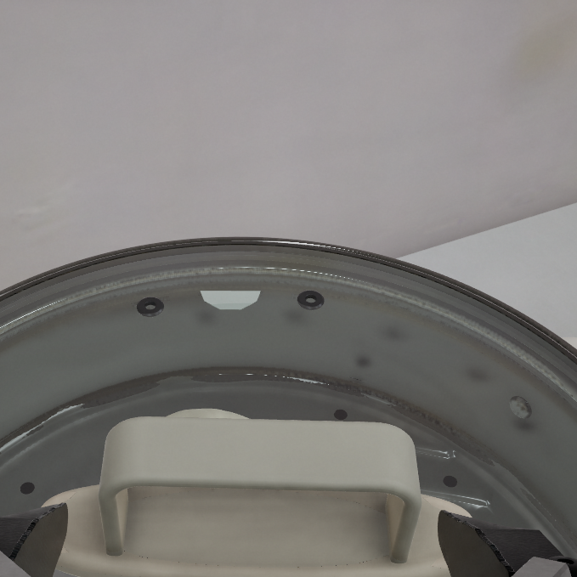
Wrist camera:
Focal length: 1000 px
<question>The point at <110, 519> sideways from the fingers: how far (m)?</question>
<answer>Left: 0.036 metres</answer>
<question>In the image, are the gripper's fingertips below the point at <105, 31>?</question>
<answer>Yes</answer>
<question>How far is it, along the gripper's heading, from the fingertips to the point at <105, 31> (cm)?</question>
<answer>30.4 centimetres</answer>
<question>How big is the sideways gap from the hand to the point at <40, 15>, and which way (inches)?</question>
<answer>Left: 4.0 inches</answer>
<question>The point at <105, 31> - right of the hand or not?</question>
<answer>No</answer>
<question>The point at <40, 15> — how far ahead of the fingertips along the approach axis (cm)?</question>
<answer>28.3 centimetres</answer>
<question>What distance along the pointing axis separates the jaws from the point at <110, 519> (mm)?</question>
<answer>13 millimetres</answer>
